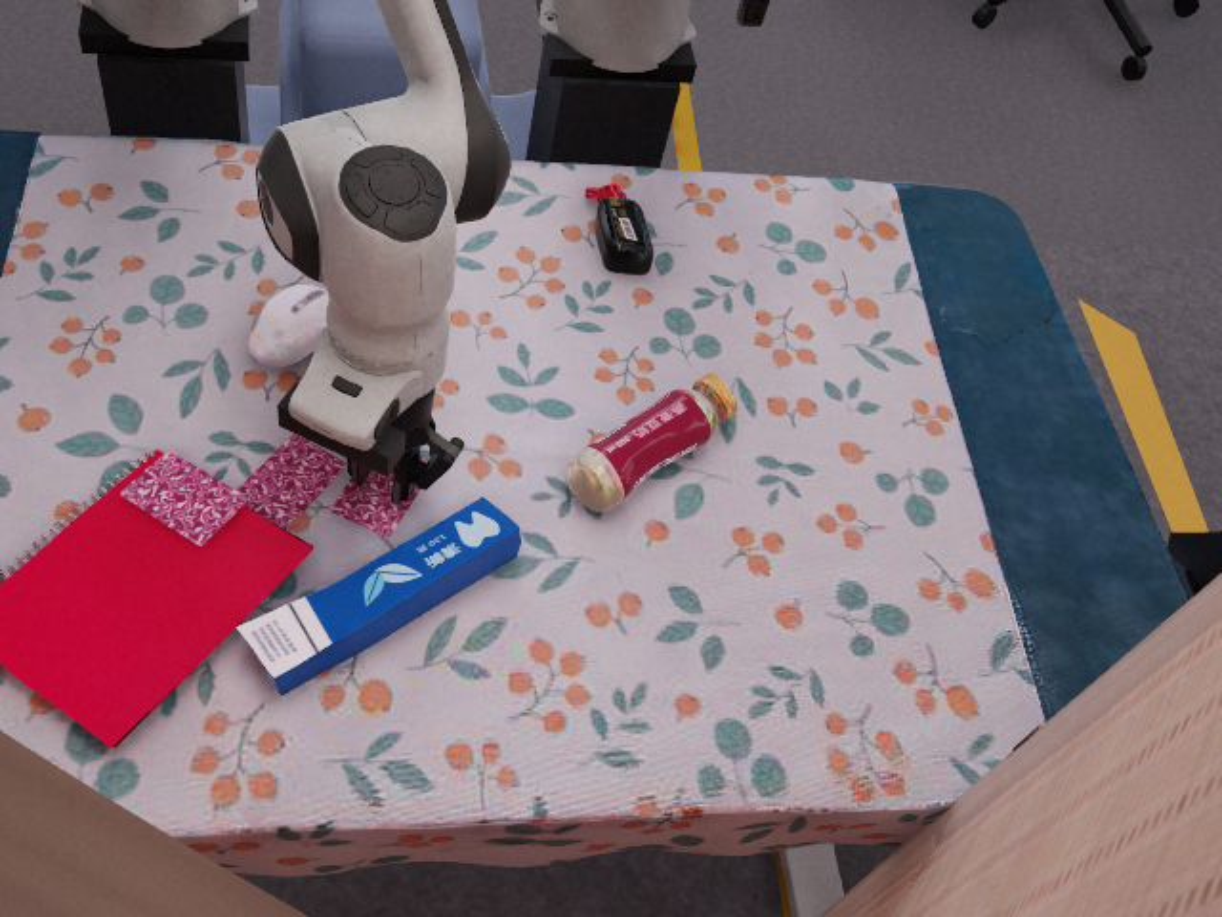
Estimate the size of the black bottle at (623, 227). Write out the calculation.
True size: about 8.0 cm
Opposite edges: (623, 198), (623, 273)
Size in the image = 273 - 198 = 75 px
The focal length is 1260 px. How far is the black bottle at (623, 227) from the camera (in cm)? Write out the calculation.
Distance from the camera = focal length * true size / size in the image = 1260 * 8.0 / 75 = 134.4 cm
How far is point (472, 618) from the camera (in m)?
1.028
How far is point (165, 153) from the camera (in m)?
1.263
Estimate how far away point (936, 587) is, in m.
1.124
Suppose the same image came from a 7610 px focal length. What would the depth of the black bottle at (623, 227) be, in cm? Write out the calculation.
Distance from the camera = focal length * true size / size in the image = 7610 * 8.0 / 75 = 811.7 cm
